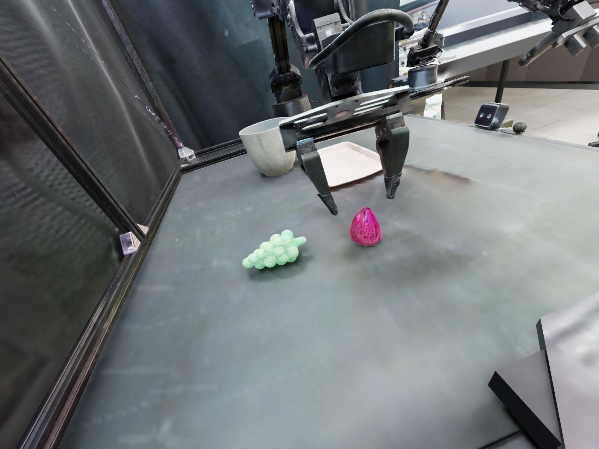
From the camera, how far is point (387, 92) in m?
0.247

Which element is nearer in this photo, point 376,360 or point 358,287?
point 376,360

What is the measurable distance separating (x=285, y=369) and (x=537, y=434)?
0.535 ft

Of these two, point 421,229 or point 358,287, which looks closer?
point 358,287

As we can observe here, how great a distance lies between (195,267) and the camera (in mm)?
356

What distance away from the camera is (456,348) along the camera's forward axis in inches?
7.27

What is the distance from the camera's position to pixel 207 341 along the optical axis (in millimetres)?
247

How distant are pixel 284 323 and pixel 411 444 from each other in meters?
0.134

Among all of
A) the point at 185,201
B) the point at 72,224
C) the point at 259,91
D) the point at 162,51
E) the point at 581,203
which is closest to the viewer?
the point at 581,203

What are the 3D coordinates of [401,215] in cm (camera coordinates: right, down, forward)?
(14.7, -1.2, 33.6)

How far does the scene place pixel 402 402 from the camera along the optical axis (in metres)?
0.166

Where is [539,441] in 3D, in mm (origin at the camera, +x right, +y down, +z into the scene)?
(130, 118, 123)

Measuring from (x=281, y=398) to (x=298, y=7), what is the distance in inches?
14.85

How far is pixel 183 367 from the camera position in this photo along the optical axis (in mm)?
230

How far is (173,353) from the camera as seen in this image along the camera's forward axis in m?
0.245

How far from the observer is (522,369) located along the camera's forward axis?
0.136 metres

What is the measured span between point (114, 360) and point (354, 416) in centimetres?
25.4
